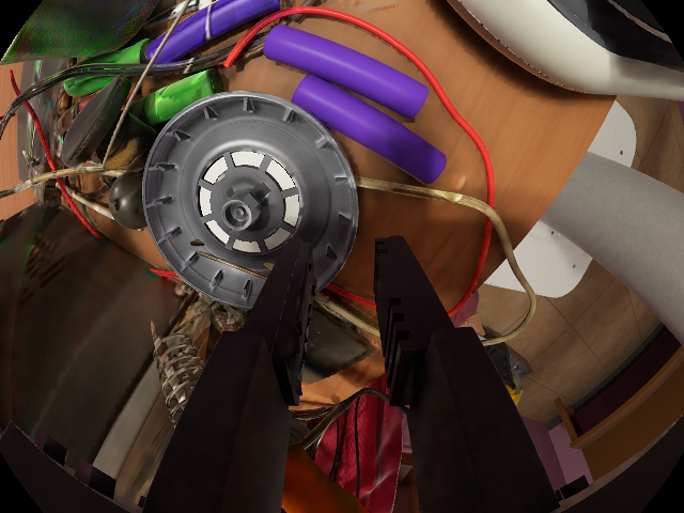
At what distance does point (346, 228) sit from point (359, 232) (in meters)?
0.017

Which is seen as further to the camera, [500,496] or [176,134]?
[176,134]

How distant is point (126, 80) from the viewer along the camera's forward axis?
0.233 ft

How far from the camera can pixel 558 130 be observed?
0.099 m

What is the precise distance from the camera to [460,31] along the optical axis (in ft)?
0.274

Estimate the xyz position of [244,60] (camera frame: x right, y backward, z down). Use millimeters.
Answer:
(-44, -95, -89)

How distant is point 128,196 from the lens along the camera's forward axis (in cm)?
10.0

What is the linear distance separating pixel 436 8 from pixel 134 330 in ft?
0.710

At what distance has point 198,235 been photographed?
12.8 cm

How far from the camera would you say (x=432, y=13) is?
0.265 ft

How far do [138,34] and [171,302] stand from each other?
16.0 centimetres

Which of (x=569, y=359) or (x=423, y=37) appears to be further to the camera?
(x=569, y=359)

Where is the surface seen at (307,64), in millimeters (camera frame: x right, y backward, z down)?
(-13, -86, -74)

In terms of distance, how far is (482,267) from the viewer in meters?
0.137

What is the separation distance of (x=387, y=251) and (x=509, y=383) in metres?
1.371

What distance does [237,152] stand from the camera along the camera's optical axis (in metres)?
0.106

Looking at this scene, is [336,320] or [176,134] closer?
[176,134]
